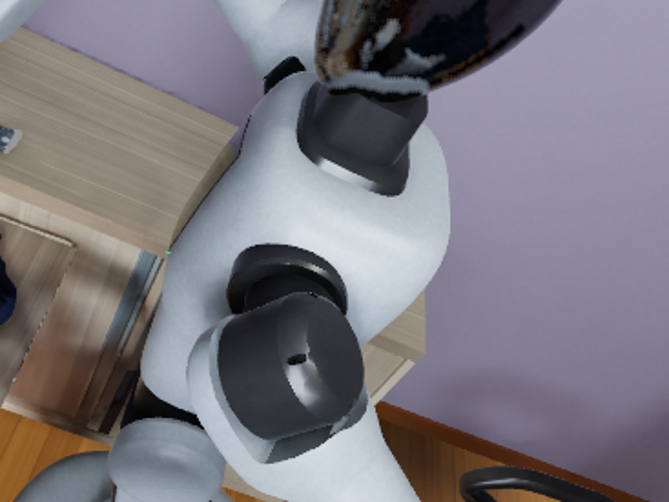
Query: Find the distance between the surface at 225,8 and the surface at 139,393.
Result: 476 millimetres
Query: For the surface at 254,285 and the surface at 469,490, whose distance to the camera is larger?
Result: The surface at 469,490
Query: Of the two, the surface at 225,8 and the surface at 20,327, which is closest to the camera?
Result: The surface at 225,8
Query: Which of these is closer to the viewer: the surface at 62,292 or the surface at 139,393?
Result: The surface at 139,393
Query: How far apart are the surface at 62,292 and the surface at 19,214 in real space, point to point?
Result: 193 millimetres
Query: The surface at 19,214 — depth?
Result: 1238 millimetres
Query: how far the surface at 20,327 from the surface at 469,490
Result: 926 millimetres
